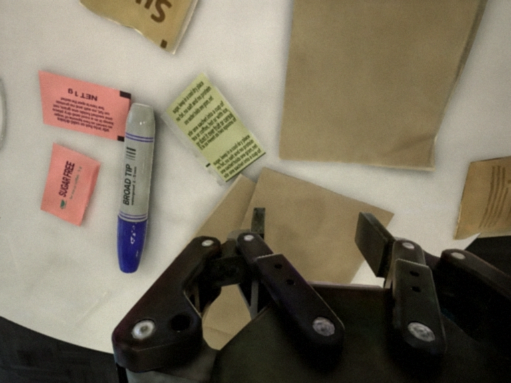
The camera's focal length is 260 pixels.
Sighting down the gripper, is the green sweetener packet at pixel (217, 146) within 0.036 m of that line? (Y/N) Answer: N
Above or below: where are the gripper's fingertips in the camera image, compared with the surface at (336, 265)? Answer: above
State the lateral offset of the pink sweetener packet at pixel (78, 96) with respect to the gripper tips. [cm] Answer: left: 16.1 cm
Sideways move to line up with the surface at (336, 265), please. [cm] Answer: right: 3.1 cm
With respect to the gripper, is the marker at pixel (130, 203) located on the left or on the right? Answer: left
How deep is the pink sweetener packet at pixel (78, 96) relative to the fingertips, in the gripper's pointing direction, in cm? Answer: 3.0 cm
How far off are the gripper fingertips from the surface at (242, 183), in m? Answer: 0.058 m
